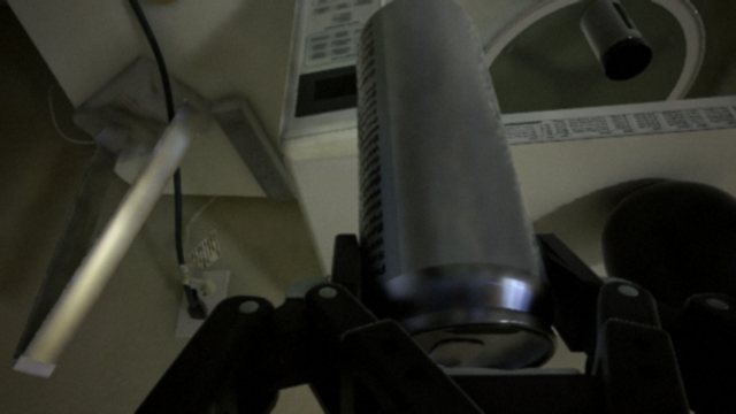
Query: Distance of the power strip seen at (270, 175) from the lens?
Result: 78.8cm
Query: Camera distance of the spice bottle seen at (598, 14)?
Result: 51.1cm
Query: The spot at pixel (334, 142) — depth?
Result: 33.3cm
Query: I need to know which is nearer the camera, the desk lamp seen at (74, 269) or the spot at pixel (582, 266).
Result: the spot at pixel (582, 266)
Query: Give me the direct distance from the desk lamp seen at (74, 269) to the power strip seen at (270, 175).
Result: 31.6cm
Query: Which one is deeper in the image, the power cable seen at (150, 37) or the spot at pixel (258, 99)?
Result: the spot at pixel (258, 99)
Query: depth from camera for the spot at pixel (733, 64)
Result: 58.3cm
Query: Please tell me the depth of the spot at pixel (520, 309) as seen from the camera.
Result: 12.2cm
